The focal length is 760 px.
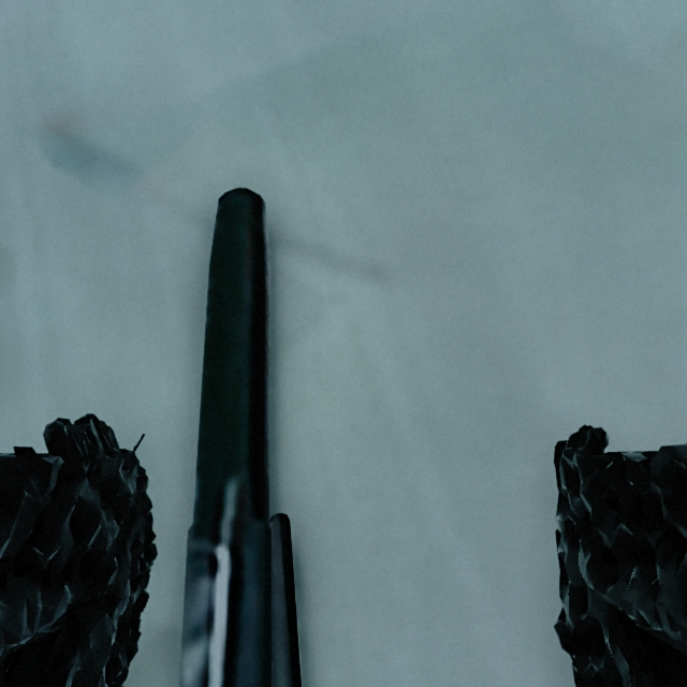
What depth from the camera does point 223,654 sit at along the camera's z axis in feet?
0.306

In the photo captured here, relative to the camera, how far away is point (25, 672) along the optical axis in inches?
2.39

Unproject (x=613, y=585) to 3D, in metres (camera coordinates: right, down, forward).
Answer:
(0.022, 0.020, 0.062)

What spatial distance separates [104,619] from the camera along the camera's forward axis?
0.066 meters

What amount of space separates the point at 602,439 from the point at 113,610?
0.152 feet

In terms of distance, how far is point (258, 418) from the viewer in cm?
11.0

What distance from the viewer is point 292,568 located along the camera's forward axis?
0.336 feet

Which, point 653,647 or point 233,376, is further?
point 233,376

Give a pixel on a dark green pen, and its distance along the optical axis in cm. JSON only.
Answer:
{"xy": [247, 569], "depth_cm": 9.9}

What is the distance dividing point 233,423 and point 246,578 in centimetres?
2.1

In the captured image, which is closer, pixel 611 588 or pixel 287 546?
pixel 611 588

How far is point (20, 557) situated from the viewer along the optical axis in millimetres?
52

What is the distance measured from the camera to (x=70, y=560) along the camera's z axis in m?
0.060

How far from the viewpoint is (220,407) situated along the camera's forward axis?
0.358ft

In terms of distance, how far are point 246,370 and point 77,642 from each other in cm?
5.5

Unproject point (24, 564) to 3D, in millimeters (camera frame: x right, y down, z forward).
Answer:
(-22, 15, 52)

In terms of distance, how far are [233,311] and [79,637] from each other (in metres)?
0.062

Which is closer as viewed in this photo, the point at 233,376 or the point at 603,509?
the point at 603,509
